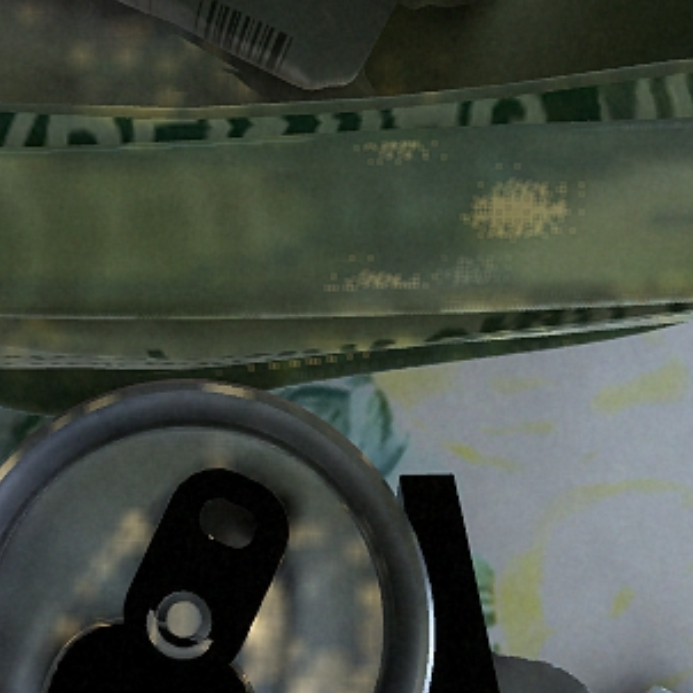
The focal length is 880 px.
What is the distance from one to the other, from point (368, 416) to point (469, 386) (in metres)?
0.032

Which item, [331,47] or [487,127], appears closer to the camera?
[487,127]

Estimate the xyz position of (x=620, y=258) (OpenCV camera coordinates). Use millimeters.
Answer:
(16, -5, 53)

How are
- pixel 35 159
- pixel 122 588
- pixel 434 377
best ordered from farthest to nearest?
pixel 434 377 → pixel 122 588 → pixel 35 159

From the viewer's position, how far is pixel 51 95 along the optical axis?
20.3 centimetres

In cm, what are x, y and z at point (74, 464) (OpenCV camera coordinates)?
(-3.2, 1.4, 10.0)

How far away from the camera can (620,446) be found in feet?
0.919

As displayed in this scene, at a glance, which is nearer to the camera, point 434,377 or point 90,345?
point 90,345

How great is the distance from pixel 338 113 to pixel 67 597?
6.6cm

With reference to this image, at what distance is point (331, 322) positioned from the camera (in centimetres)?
5.3

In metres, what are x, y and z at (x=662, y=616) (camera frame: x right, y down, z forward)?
(0.098, 0.085, 0.285)

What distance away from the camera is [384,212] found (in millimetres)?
50

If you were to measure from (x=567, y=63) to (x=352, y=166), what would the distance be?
151mm

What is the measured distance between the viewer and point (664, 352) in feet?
0.924

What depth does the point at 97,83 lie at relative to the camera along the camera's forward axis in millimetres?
199

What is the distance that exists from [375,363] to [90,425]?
8.1 cm

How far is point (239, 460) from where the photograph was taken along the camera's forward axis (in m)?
0.102

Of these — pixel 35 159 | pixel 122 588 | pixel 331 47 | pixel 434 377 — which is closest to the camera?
pixel 35 159

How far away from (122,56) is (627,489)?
19.4 centimetres

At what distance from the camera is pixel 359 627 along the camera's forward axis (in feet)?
0.319

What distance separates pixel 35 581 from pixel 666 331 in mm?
230

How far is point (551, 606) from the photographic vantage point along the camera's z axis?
27.8cm
